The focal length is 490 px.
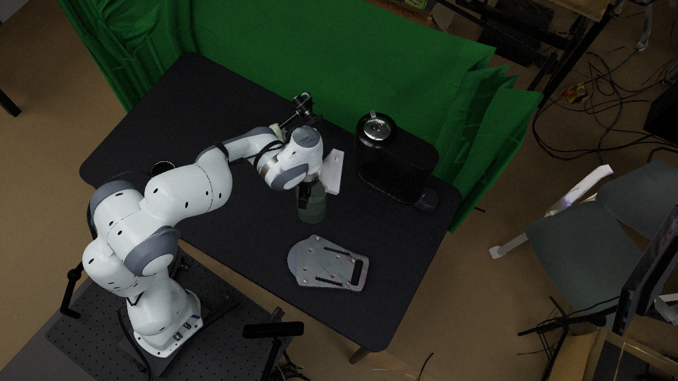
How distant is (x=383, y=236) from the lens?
1787 mm

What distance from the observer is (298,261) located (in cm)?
171.1

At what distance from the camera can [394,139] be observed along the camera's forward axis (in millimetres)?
1614

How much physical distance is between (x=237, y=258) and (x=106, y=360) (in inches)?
20.14

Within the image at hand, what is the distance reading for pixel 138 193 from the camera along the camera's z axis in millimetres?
1038

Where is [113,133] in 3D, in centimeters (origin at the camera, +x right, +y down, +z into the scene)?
(-86.9, -21.8, 190.0)

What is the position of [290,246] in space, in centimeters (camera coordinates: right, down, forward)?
(-17.3, 19.9, 175.4)

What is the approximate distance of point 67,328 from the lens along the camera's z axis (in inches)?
62.97

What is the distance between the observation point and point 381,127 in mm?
1605

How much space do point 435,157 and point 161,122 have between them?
107.4 centimetres

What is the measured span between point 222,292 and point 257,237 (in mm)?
225

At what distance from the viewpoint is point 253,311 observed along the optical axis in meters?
1.645

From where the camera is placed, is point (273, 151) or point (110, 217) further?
point (273, 151)

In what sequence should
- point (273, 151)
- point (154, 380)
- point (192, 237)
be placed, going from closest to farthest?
1. point (273, 151)
2. point (154, 380)
3. point (192, 237)

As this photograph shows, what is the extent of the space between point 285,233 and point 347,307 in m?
0.344

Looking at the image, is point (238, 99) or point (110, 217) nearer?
point (110, 217)

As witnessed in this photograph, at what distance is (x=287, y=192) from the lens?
1.839 meters
